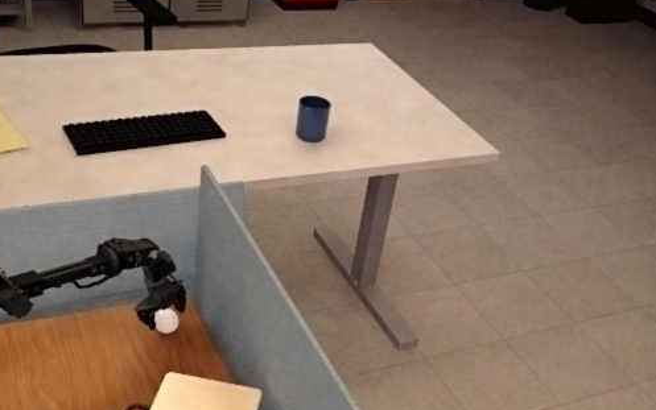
How far into the scene is the desk mug at 306,119, counting from the camera? In m, please.
Answer:
around 2.05m
How far away from the viewer does the black keyboard at 124,131 sit? In m, please.
Answer:
around 1.97m
Which of pixel 9,173 and pixel 346,119 is at the greater distance from the camera?
Answer:
pixel 346,119
Depth comparison between pixel 525,371 and pixel 147,160: which is farther?
Answer:
pixel 525,371
Range to pixel 515,313? In m, please.
Answer:
around 2.80m
the depth at pixel 382,132? In m, please.
Answer:
around 2.20m
